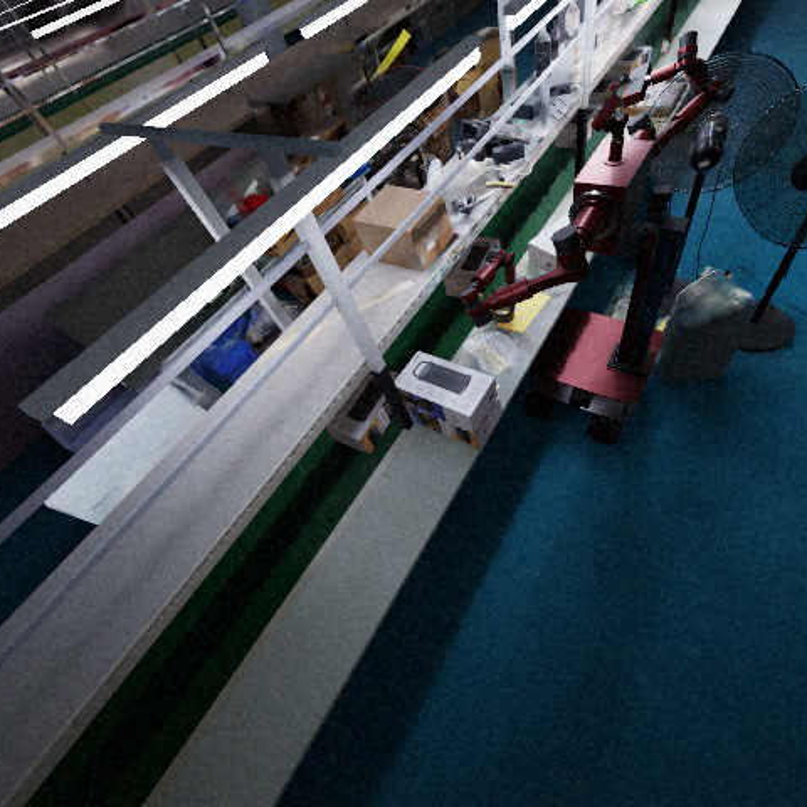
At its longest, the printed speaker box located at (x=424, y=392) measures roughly 0.37 m.
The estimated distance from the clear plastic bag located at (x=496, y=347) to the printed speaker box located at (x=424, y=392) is 0.53 m.
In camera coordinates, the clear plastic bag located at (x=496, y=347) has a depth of 1.91 m.
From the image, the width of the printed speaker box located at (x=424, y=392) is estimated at 0.22 m.
